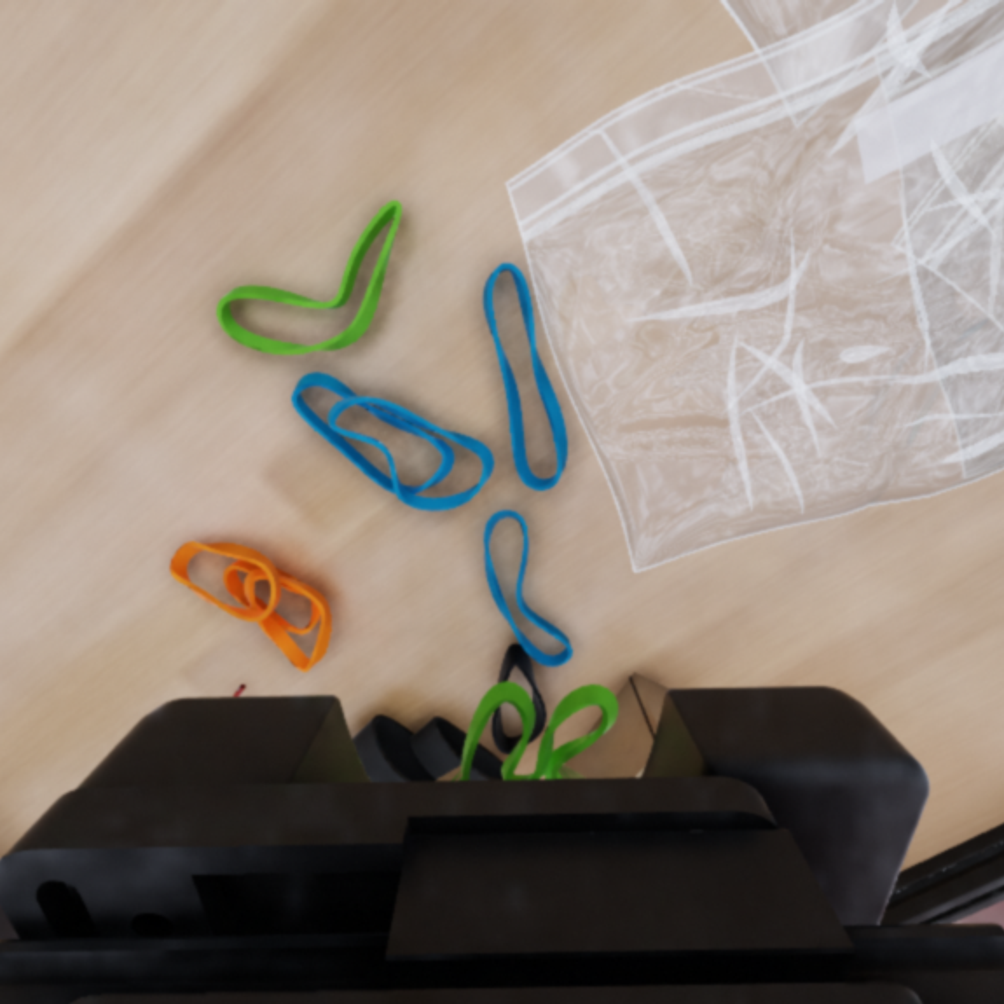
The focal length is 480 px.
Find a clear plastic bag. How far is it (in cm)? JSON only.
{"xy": [852, 178], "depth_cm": 13.7}
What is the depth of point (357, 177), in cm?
15.7
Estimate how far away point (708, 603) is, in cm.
21.3
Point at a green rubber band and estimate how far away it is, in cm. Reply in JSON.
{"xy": [587, 694], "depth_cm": 12.9}
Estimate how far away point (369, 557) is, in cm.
20.1
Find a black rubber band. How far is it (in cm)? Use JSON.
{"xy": [521, 662], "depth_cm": 20.8}
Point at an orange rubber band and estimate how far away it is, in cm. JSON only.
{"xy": [269, 570], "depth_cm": 18.7}
